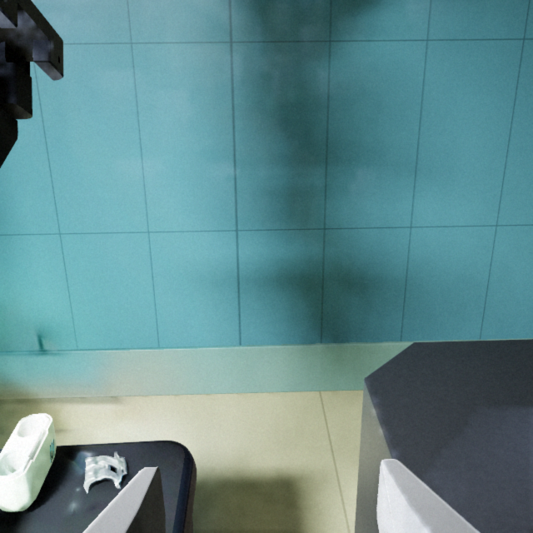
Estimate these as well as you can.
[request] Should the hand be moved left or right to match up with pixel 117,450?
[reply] left
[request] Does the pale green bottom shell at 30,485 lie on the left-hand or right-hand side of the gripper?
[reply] left
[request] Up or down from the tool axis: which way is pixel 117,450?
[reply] down
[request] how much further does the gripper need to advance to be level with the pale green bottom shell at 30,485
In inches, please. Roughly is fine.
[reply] 6 in
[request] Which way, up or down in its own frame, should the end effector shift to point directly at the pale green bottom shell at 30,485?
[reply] down
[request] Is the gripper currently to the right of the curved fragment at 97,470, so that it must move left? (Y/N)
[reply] Y
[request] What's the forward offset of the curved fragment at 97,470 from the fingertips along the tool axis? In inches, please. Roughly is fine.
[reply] 7 in
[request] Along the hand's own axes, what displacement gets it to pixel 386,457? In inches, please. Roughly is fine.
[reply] 4 in right, then 9 in down, then 10 in forward
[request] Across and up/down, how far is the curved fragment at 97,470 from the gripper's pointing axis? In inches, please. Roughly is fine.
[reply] 4 in left, then 7 in down
